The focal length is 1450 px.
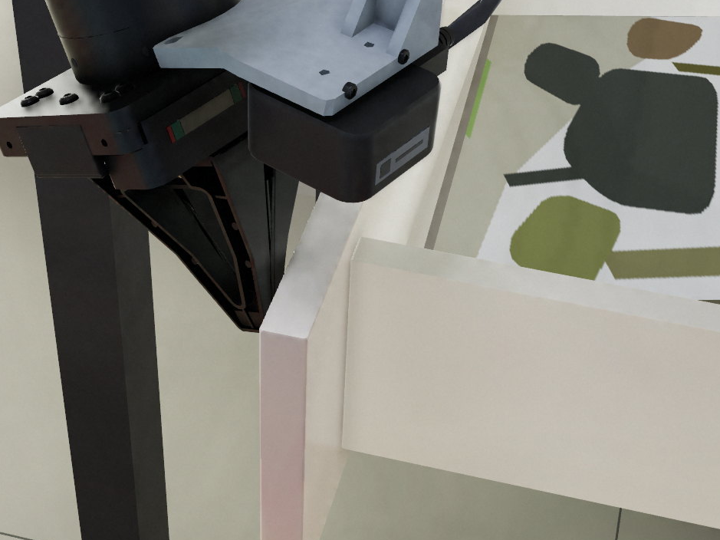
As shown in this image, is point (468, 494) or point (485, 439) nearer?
point (485, 439)

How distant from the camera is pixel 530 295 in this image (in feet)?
1.608

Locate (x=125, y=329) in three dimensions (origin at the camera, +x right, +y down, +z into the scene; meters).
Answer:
(-0.131, 0.033, 0.809)

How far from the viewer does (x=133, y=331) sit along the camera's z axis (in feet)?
2.701

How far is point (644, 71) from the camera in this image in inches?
27.55

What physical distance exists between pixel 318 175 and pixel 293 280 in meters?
0.083

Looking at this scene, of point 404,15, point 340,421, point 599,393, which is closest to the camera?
point 404,15

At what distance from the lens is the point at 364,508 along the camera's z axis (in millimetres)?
1261

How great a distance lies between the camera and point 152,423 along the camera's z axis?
894 millimetres

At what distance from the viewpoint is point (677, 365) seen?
0.494m

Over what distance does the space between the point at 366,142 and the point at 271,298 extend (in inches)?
4.49

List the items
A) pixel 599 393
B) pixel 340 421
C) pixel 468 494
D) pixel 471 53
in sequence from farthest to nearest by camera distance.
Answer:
pixel 468 494
pixel 471 53
pixel 340 421
pixel 599 393

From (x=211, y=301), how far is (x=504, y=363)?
964mm

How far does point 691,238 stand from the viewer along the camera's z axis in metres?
0.604

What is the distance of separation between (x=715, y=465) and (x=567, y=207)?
0.143 m

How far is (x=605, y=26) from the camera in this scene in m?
0.731

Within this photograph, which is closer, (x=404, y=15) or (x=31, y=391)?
(x=404, y=15)

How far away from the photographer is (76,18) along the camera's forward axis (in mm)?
427

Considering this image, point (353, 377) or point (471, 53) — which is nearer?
point (353, 377)

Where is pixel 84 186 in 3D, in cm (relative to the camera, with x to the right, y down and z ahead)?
(-14.1, -4.3, 74.3)

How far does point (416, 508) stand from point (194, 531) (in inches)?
7.59

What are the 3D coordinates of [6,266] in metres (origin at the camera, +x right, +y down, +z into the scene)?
(-0.362, -0.004, 1.484)

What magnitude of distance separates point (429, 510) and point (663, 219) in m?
0.693
